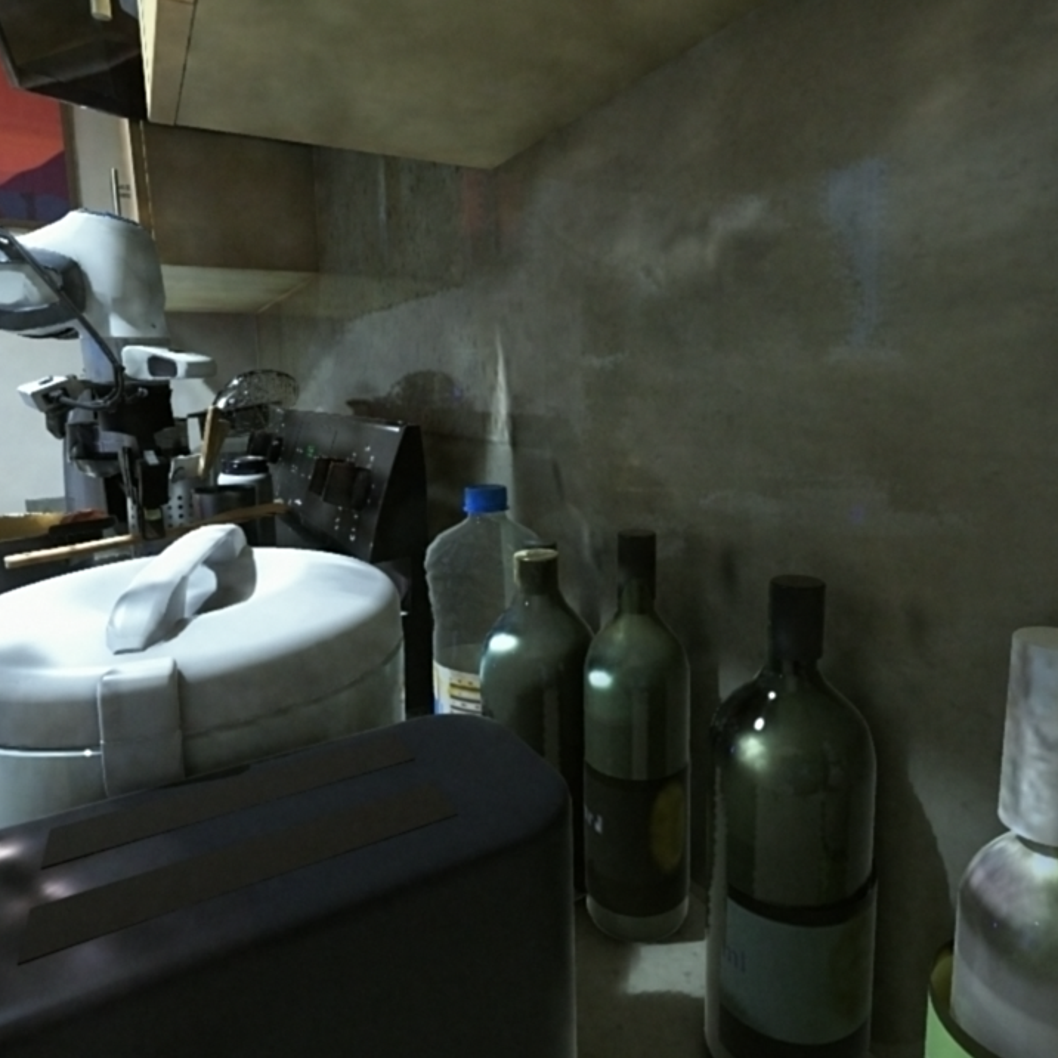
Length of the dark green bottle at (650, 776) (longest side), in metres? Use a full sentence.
End to end, the dark green bottle at (650, 776) spans about 0.277 meters.
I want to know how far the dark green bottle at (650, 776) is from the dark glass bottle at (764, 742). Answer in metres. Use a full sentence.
From the dark green bottle at (650, 776) to the dark glass bottle at (764, 742) it is 0.140 meters.
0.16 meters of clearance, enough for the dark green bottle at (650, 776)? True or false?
True
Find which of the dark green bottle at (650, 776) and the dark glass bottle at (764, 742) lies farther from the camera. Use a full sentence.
Of the dark green bottle at (650, 776) and the dark glass bottle at (764, 742), the one with the larger depth is the dark green bottle.
